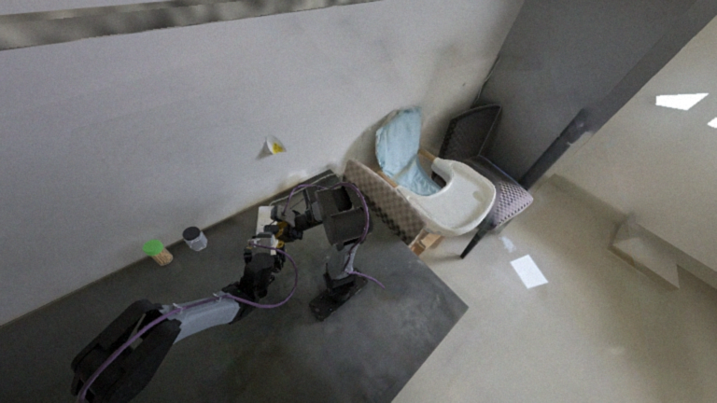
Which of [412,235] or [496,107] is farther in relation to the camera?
[496,107]

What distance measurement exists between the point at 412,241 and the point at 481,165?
110.5 cm

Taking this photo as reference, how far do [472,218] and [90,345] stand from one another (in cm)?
124.0

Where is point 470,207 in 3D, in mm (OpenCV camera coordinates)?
(538, 29, 1221)

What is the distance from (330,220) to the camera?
50.9 cm

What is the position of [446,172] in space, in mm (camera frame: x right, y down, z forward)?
(475, -158, 1361)

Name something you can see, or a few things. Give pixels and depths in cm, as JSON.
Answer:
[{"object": "high chair", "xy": [450, 209], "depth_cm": 119.7}]

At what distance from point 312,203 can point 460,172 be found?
0.959 metres

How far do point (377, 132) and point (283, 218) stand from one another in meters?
0.635

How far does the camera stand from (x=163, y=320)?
43.3cm

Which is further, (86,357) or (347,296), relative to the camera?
(347,296)

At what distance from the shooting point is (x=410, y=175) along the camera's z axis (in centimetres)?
141.3

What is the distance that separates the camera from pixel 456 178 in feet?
4.388

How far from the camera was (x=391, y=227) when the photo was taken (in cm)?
111.6

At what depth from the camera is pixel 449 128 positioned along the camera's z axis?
58.88 inches

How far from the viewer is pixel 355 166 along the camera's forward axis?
1.138 meters

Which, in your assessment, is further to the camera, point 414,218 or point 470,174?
point 470,174

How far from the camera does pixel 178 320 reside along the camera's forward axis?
43.9 cm
